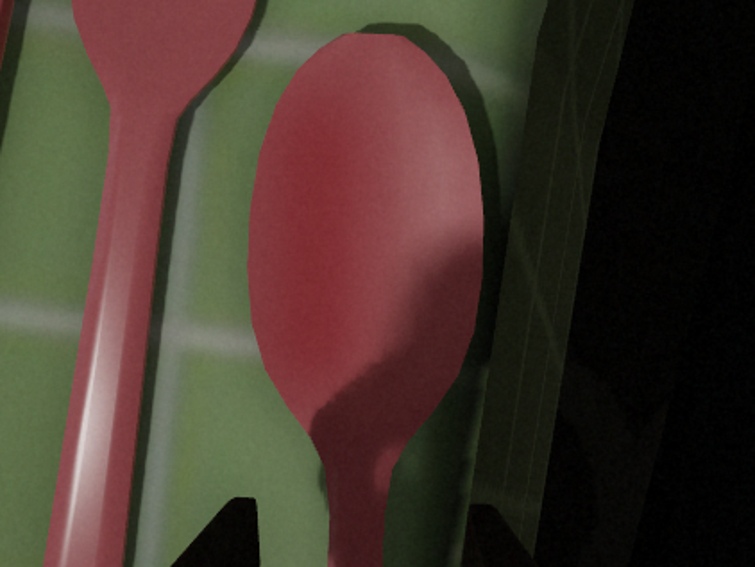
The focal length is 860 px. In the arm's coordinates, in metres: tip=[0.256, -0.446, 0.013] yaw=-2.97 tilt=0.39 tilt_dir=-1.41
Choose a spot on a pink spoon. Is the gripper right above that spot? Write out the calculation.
Pink spoon: at (358, 131)
Spot straight below the gripper: (364, 491)
Offset right in the picture ≈ -0.002 m
Offset up in the picture ≈ 0.051 m
Picture right, in the arm's axes = (cos(yaw), sin(yaw)) = (cos(-2.97), sin(-2.97)) = (-0.985, -0.171)
Picture up, in the arm's axes = (-sin(yaw), cos(yaw)) = (0.171, -0.985)
Move = offset right · picture right + offset up · picture up = -0.002 · (-0.985, -0.171) + 0.051 · (0.171, -0.985) = (0.011, -0.050) m
New position = tip + move = (0.256, -0.446) + (0.011, -0.050) = (0.267, -0.496) m
Length of the move = √(0.011² + (-0.050)²) = 0.051 m
Lined up (within 0.02 m)? 0.051 ≥ 0.02, so no
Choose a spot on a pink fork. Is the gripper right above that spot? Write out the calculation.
Pink fork: at (158, 43)
Spot straight below the gripper: (364, 491)
Offset right in the picture ≈ -0.030 m
Offset up in the picture ≈ 0.062 m
Picture right, in the arm's axes = (cos(yaw), sin(yaw)) = (cos(-2.97), sin(-2.97)) = (-0.985, -0.171)
Picture up, in the arm's axes = (-sin(yaw), cos(yaw)) = (0.171, -0.985)
Move = offset right · picture right + offset up · picture up = -0.030 · (-0.985, -0.171) + 0.062 · (0.171, -0.985) = (0.040, -0.056) m
New position = tip + move = (0.256, -0.446) + (0.040, -0.056) = (0.296, -0.502) m
Length of the move = √(0.040² + (-0.056)²) = 0.069 m
Lined up (within 0.02 m)? 0.069 ≥ 0.02, so no
